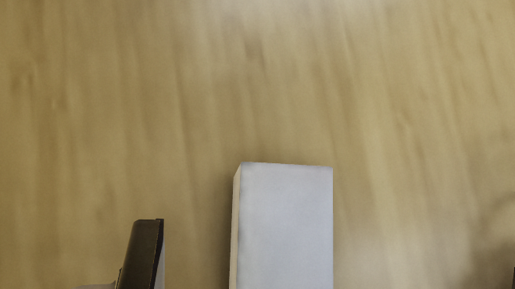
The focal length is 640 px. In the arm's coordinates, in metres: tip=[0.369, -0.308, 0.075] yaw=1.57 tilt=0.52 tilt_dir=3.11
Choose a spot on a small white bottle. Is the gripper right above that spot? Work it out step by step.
Small white bottle: at (265, 211)
Where the gripper would land: (293, 244)
Error right in the image ≈ -0.010 m
Error up in the image ≈ 0.012 m
Image right, in the arm's axes = (cos(yaw), sin(yaw)) = (cos(1.57), sin(1.57)) = (0.001, 1.000)
Image up, in the arm's axes = (-sin(yaw), cos(yaw)) = (-1.000, 0.001)
Move = error right × image right + error up × image up = -0.010 × (0.001, 1.000) + 0.012 × (-1.000, 0.001) = (-0.012, -0.010) m
Target = tip + move = (0.369, -0.308) + (-0.012, -0.010) = (0.357, -0.318) m
Length of the move = √((-0.012)² + (-0.010)²) = 0.016 m
Lined up (within 0.02 m)? 0.016 < 0.02, so yes
